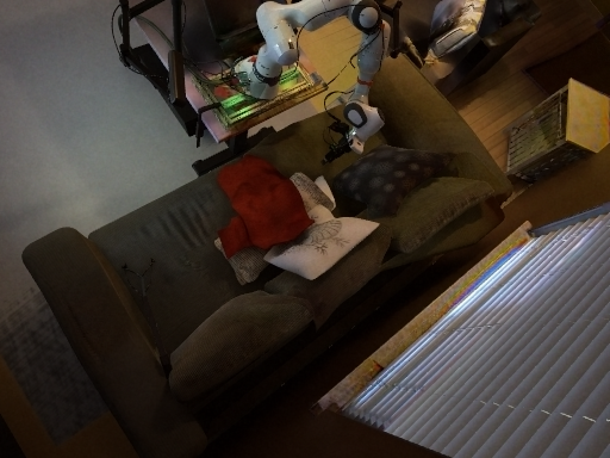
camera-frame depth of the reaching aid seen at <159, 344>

That's 150 centimeters.

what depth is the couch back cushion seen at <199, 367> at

Roughly 138 centimeters.

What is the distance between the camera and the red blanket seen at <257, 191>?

That's 202 centimeters.

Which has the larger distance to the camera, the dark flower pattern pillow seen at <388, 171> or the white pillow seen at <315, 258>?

The dark flower pattern pillow is further away.

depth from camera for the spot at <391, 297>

Its depth is about 256 centimeters.

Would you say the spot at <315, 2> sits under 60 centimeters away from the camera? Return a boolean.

False

